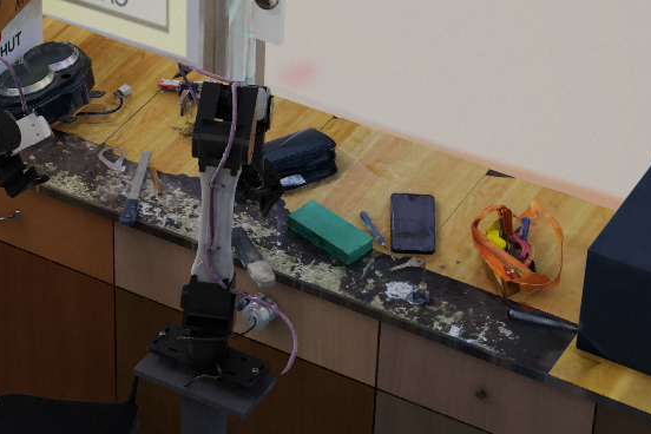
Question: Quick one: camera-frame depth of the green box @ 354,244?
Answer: 4.30 m.

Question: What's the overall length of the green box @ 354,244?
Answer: Maybe 0.15 m.

